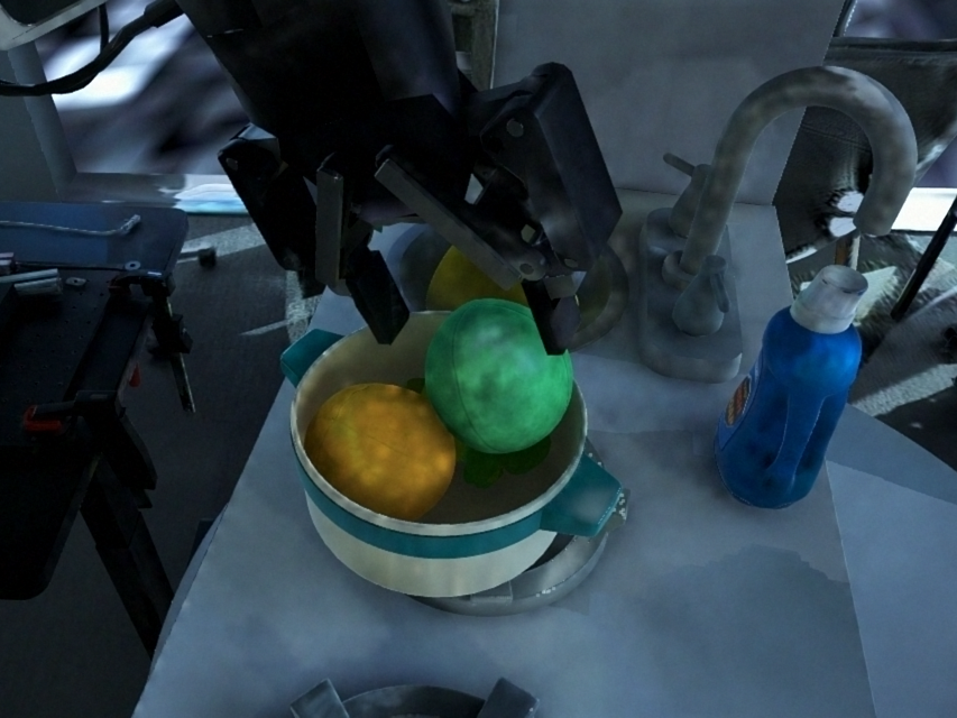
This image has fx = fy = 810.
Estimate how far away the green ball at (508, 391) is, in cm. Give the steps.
Real size ≈ 6.3 cm
Opposite edges: (444, 321), (547, 433)
Size in the image = √((547 - 444)² + (433 - 321)²) = 152 px
Distance = focal length · real size / size in the image = 810 · 6.3 / 152 = 33.6 cm
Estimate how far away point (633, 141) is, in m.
0.593
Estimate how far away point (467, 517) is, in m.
0.369
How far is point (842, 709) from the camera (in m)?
0.338
